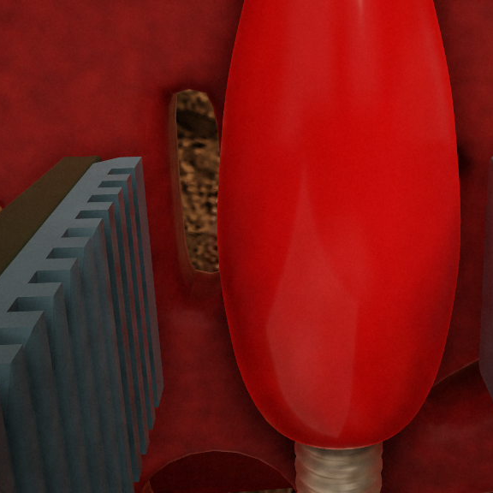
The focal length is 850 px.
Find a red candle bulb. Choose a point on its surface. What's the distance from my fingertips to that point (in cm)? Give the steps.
Where the fingertips would meet: at (314, 272), depth ≈ 8.2 cm
Red candle bulb: at (319, 84), depth ≈ 6.8 cm
Forward = object depth - fingertip depth = 6.8 - 8.2 = -1.4 cm
Right of the fingertips ≈ 0.1 cm
Down from the fingertips ≈ -1.6 cm
Distance = √(forward² + right² + down²) = √((-1.4)² + 0.1² + (-1.6)²) = 2.1 cm
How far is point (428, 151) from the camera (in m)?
0.073
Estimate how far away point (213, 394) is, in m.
0.105
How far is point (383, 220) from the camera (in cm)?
7.2
